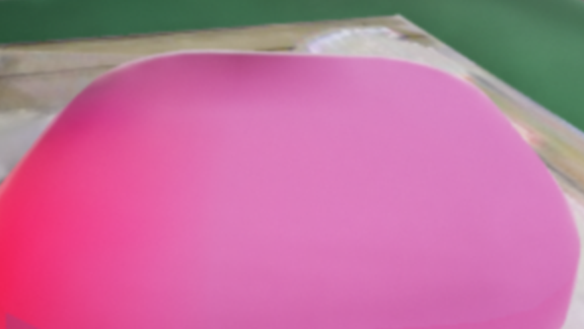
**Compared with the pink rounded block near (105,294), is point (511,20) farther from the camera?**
yes

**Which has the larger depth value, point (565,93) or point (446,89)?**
point (565,93)

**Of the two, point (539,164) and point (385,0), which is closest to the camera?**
point (539,164)

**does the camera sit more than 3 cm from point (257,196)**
yes

